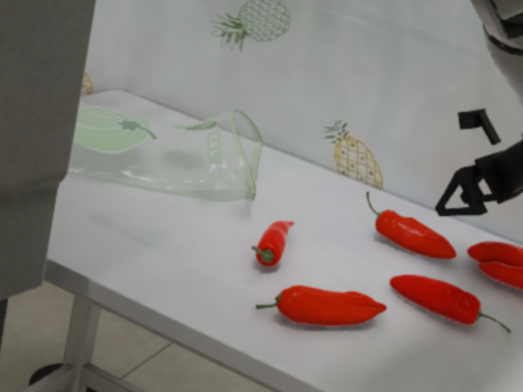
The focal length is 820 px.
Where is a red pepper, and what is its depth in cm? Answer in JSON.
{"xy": [424, 237], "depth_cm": 119.8}
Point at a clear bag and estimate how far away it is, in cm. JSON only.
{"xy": [112, 146], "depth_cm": 115.4}
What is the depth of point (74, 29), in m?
0.728
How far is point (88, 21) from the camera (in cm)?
73.7
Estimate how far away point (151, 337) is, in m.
2.134
